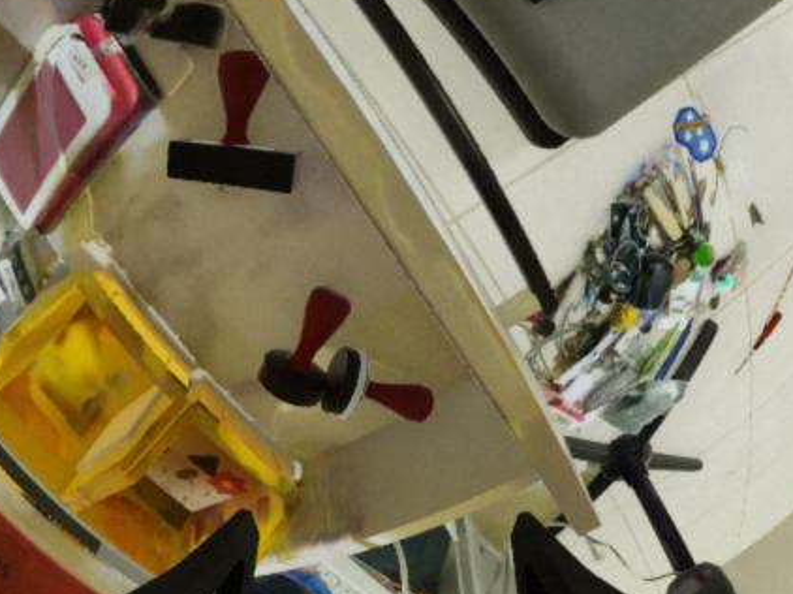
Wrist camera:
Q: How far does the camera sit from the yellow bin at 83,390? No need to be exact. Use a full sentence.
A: In this image, the depth of the yellow bin at 83,390 is roughly 27 centimetres.
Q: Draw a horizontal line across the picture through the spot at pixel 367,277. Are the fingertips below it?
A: Yes.
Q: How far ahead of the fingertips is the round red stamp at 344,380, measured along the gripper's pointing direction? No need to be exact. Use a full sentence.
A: In the gripper's forward direction, the gap from the tips to the round red stamp at 344,380 measures 12 centimetres.
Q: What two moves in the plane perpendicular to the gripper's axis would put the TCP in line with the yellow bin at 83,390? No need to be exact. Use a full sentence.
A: The in-plane displacement from the gripper axis to the yellow bin at 83,390 amounts to 28 centimetres to the left and 8 centimetres down.
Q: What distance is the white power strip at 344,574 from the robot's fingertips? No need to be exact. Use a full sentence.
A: The white power strip at 344,574 is located 44 centimetres from the end effector's fingertips.
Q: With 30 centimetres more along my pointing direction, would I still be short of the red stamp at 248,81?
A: No
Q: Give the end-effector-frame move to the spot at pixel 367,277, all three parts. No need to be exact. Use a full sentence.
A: In the tool frame, the spot at pixel 367,277 is offset from the fingertips by 1 centimetre to the left, 2 centimetres up and 16 centimetres forward.
